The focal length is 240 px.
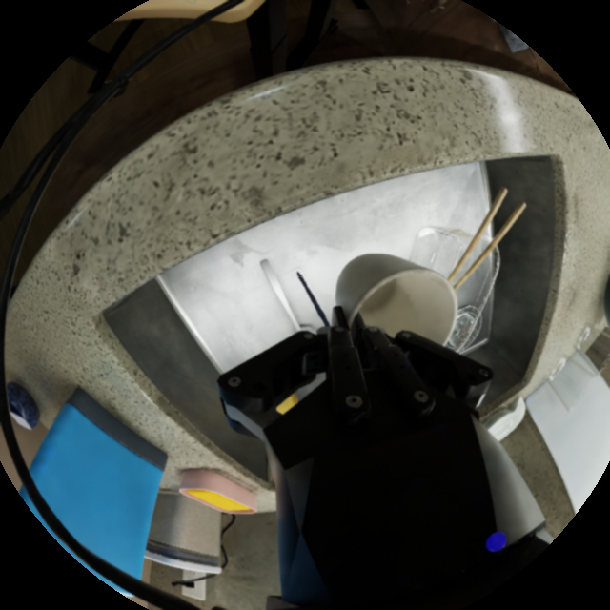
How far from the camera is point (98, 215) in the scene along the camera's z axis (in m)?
0.114

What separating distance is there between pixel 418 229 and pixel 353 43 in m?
1.075

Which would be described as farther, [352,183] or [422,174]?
[422,174]

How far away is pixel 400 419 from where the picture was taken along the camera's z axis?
0.230 ft

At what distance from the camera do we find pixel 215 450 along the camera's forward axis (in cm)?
25.8

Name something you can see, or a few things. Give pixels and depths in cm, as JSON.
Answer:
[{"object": "pink soap dish", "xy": [212, 483], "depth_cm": 25.0}, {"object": "chopstick", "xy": [501, 231], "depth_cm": 21.1}]

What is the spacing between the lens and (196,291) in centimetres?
31.0

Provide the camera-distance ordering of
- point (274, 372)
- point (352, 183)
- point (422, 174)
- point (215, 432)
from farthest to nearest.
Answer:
point (215, 432)
point (422, 174)
point (352, 183)
point (274, 372)

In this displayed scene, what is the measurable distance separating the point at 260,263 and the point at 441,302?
222mm

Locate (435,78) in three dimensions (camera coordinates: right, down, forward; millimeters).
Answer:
(90, -157, 91)

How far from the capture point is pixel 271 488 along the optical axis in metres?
0.327

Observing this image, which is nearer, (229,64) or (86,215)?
(86,215)

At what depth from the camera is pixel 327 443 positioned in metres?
0.063

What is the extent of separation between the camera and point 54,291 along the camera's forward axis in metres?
0.130

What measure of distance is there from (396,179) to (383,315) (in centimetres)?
18.4

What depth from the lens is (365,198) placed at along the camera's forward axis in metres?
0.276

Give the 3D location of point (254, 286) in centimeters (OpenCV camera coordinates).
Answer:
(-7.0, -2.6, 32.0)

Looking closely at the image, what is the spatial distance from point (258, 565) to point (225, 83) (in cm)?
151.5
